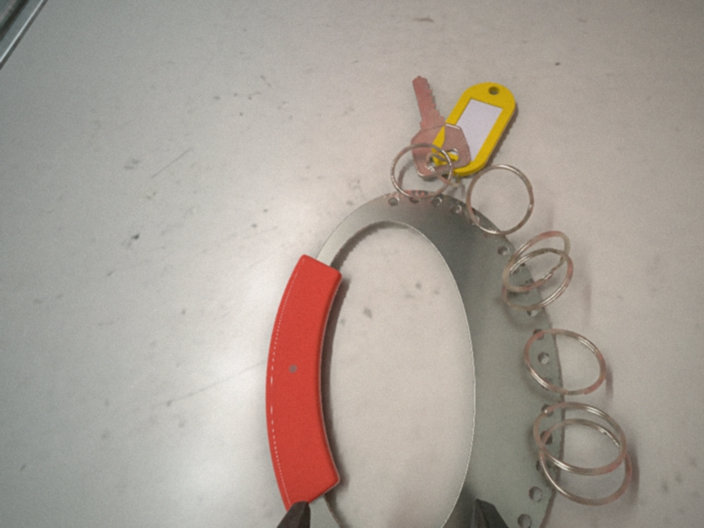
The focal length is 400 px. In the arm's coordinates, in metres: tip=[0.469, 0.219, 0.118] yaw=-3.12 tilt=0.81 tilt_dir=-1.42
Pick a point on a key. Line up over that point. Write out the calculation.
Key: at (470, 126)
Spot straight below the gripper: (400, 504)
Error right in the image ≈ 0.024 m
Error up in the image ≈ 0.139 m
Image right, in the arm's axes = (cos(yaw), sin(yaw)) = (cos(-3.12), sin(-3.12)) = (-1.000, -0.022)
Image up, in the arm's axes = (-sin(yaw), cos(yaw)) = (0.022, -1.000)
Move = error right × image right + error up × image up = 0.024 × (-1.000, -0.022) + 0.139 × (0.022, -1.000) = (-0.021, -0.140) m
Target = tip + move = (0.469, 0.219) + (-0.021, -0.140) = (0.448, 0.079) m
Distance to move = √((-0.021)² + (-0.140)²) = 0.142 m
Lined up before moving (within 0.02 m)? 0.142 ≥ 0.02, so no
